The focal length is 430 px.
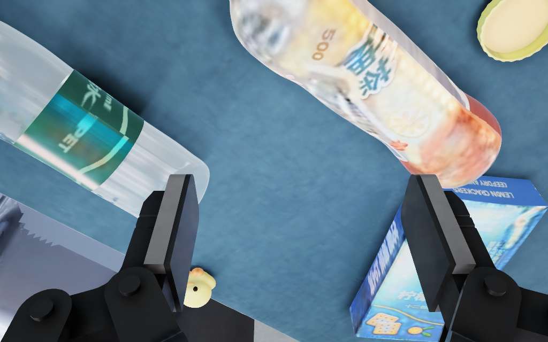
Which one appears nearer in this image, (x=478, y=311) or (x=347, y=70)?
(x=478, y=311)

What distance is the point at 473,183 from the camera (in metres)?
0.35

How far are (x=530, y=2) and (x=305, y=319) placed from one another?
1.298ft

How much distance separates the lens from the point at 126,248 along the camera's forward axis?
42.5cm

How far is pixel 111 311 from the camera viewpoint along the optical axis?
0.10m

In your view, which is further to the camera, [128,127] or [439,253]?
[128,127]

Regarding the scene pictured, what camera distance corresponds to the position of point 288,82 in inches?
11.97

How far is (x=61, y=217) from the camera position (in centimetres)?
39.5

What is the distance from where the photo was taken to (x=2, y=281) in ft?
1.64

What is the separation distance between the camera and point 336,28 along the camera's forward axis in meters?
0.22

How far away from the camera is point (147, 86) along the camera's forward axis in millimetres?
306

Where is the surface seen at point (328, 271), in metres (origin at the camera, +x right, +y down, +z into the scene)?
(0.058, 0.105, 0.450)

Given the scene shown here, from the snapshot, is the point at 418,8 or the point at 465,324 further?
the point at 418,8

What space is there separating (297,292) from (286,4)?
1.126ft

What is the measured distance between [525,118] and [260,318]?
0.35 m

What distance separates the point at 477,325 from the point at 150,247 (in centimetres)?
8.0

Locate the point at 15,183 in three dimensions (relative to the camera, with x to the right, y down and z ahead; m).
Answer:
(-0.221, 0.011, 0.367)

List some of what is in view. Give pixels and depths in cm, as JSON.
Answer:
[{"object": "drink bottle", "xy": [441, 134], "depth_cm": 26.1}]
